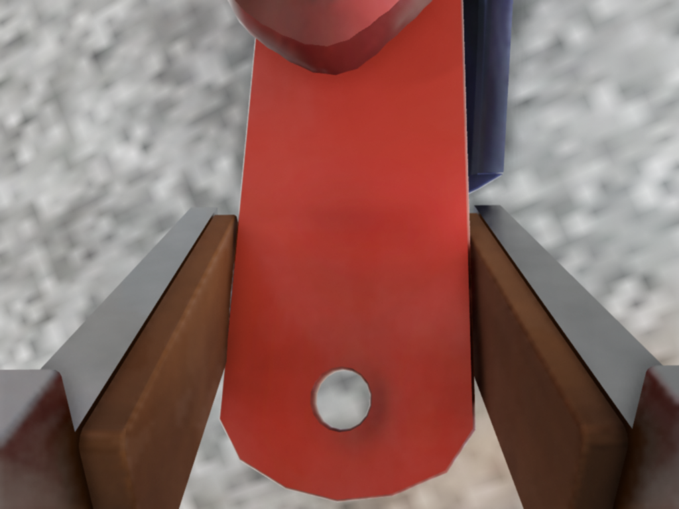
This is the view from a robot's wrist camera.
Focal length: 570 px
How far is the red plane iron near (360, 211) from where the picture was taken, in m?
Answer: About 0.074 metres.
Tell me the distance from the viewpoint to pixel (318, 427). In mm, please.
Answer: About 67 millimetres.
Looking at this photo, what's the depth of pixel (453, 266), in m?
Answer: About 0.069 metres.
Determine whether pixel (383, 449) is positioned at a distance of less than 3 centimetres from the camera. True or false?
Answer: False.
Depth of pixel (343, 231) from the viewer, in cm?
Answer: About 7.3 centimetres.
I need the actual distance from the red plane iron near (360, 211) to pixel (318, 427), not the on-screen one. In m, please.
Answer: About 0.027 metres.
